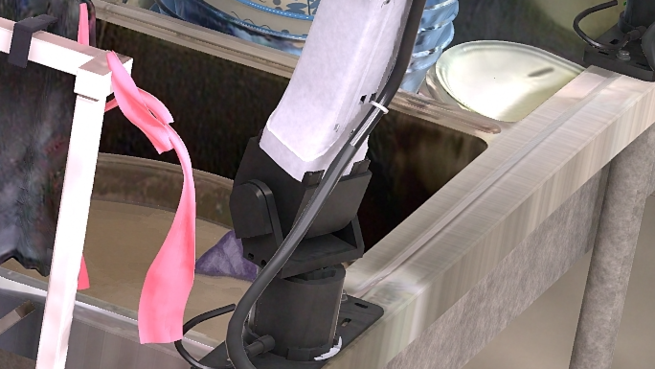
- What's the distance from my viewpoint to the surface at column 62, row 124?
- Approximately 2.71 meters.
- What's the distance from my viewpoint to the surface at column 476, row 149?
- Approximately 3.29 meters.
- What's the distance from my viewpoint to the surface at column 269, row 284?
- Approximately 2.80 meters.
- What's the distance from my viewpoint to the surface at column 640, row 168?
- Approximately 3.56 meters.
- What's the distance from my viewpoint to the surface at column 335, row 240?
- Approximately 2.83 meters.
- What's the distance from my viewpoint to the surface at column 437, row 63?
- Approximately 3.75 meters.
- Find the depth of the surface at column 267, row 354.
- Approximately 2.81 meters.
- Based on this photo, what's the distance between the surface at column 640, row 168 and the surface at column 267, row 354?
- Approximately 0.83 meters.
